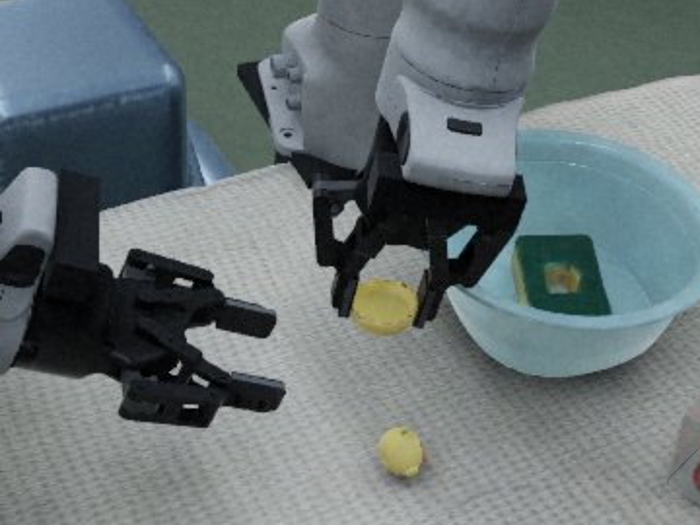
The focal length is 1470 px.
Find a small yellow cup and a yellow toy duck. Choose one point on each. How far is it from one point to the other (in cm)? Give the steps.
Small yellow cup: at (397, 300), depth ~ 103.0 cm
Yellow toy duck: at (397, 440), depth ~ 106.6 cm
Difference across the image ~ 10.4 cm
Depth difference = 106.6 - 103.0 = 3.6 cm
Straight-line distance = sqrt(difference across the image**2 + depth difference**2) = sqrt(10.4**2 + 3.6**2) = 11.0 cm
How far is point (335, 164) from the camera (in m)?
1.358
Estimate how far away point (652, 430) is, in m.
1.150
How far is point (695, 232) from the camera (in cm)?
122.8
